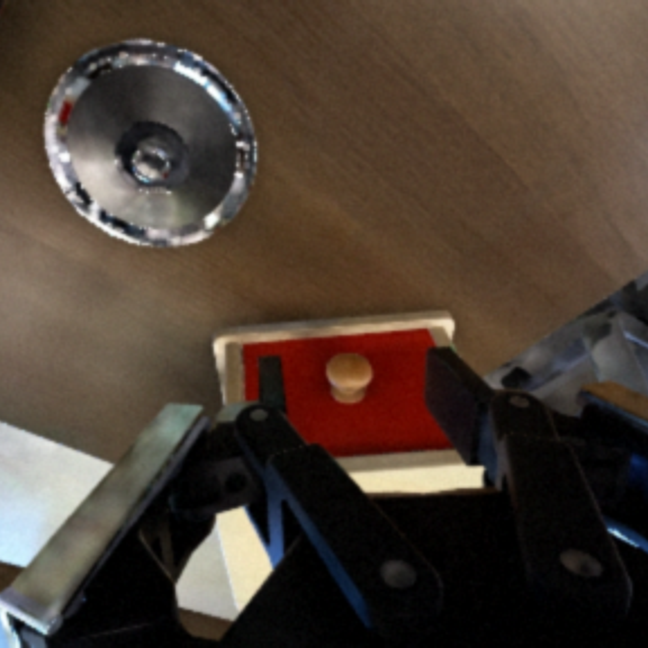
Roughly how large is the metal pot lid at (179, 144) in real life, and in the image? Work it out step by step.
True size ≈ 9.8 cm
Edge pixels: (45, 144), (255, 144)
Size in pixels = 255 - 45 = 210 px
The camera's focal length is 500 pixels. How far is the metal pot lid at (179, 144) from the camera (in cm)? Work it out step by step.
Distance = focal length * true size / size in pixels = 500 * 9.8 / 210 = 23.3 cm
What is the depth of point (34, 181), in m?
0.245
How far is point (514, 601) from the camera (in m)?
0.072
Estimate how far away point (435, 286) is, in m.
0.295
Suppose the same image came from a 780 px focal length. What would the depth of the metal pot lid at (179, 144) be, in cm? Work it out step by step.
Distance = focal length * true size / size in pixels = 780 * 9.8 / 210 = 36.4 cm
